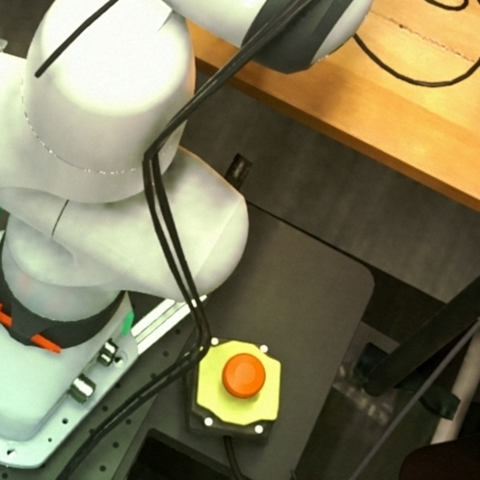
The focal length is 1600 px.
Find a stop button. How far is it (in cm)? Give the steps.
Location: (244, 407)
Edges: (182, 383), (279, 394)
Size in pixels = sqrt((279 - 182)^2 + (394 - 383)^2) = 98 px
Physical size: about 9.5 cm
Depth = focal length * physical size / size in pixels = 1600 * 9.5 / 98 = 155.1 cm
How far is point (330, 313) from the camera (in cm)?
159.6
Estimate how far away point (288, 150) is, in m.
2.586
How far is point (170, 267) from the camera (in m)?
1.116
